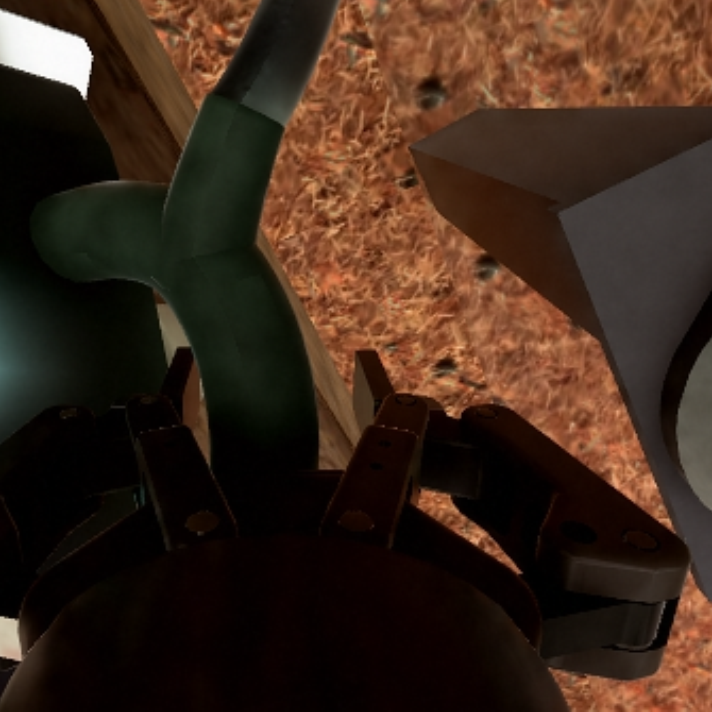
fingertip line-up move for the point at (608, 296) ... Right: 144 millimetres, up: 7 millimetres
forward fingertip travel left to the point at (608, 296) ... 65 millimetres
